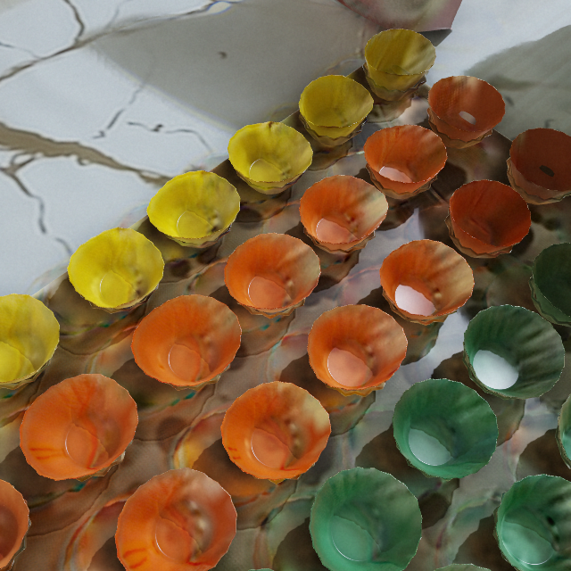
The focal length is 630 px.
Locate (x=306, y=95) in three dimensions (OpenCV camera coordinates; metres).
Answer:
(0.012, -0.106, 0.352)

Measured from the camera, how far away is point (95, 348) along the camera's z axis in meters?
0.293

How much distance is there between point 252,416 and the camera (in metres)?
0.273

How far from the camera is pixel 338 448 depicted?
0.908 ft

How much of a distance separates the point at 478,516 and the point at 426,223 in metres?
0.148

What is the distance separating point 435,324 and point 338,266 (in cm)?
5.6

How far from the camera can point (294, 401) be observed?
0.888ft

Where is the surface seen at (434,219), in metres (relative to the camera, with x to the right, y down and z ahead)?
(0.079, -0.036, 0.338)

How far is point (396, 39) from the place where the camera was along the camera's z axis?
1.231 ft

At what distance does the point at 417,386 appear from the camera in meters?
0.268

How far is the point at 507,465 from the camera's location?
27.7 cm

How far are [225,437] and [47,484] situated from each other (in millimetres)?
79

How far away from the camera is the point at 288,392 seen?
26.9 cm

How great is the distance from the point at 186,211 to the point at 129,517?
0.506 ft

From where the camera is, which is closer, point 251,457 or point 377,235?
point 251,457

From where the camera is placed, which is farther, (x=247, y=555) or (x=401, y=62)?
(x=401, y=62)

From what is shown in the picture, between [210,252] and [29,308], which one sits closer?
[29,308]

